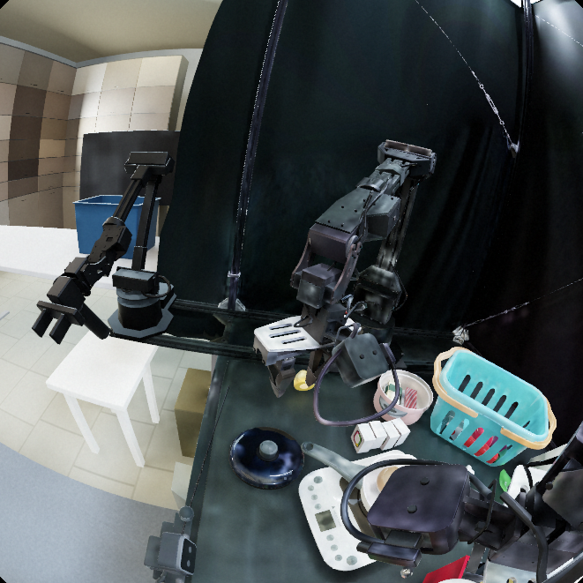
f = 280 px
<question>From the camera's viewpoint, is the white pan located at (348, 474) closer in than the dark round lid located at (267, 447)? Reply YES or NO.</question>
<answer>YES</answer>
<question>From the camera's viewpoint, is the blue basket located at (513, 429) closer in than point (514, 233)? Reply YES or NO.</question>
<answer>YES</answer>
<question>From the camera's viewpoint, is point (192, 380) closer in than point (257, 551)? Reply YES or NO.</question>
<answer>NO</answer>
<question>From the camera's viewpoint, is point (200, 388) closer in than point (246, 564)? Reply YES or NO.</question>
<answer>NO</answer>
